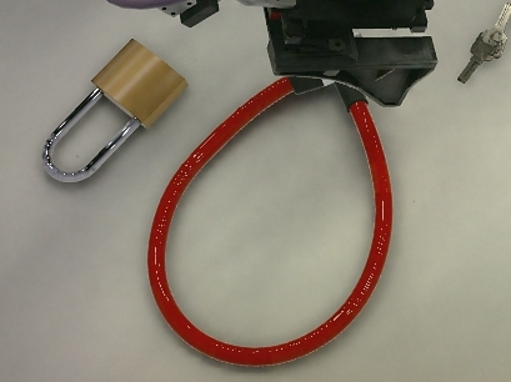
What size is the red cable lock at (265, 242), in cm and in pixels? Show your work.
True size ≈ 19.6 cm
Edge pixels: (175, 333), (377, 131)
Apparent size = √((377 - 175)² + (333 - 131)²) = 286 px
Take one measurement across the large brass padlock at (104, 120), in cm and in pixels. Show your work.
True size ≈ 11.6 cm
Edge pixels: (51, 176), (162, 60)
Apparent size = √((162 - 51)² + (176 - 60)²) = 161 px
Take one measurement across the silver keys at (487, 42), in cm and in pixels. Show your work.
True size ≈ 2.2 cm
Edge pixels: (476, 37), (503, 51)
Apparent size = √((503 - 476)² + (51 - 37)²) = 30 px
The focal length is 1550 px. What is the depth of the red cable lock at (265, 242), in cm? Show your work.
Distance from the camera = focal length · true size / apparent size = 1550 · 19.6 / 286 = 106.2 cm
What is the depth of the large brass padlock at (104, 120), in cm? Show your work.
Distance from the camera = focal length · true size / apparent size = 1550 · 11.6 / 161 = 111.7 cm
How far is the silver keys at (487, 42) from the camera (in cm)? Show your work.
Distance from the camera = focal length · true size / apparent size = 1550 · 2.2 / 30 = 113.7 cm
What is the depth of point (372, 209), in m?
1.084
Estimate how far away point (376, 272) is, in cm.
105.1
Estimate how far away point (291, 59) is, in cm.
90.6
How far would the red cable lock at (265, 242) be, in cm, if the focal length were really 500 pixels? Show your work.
Distance from the camera = focal length · true size / apparent size = 500 · 19.6 / 286 = 34.3 cm
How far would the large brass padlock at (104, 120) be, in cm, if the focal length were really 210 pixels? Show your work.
Distance from the camera = focal length · true size / apparent size = 210 · 11.6 / 161 = 15.1 cm
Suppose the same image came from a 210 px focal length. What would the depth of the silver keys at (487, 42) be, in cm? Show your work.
Distance from the camera = focal length · true size / apparent size = 210 · 2.2 / 30 = 15.4 cm
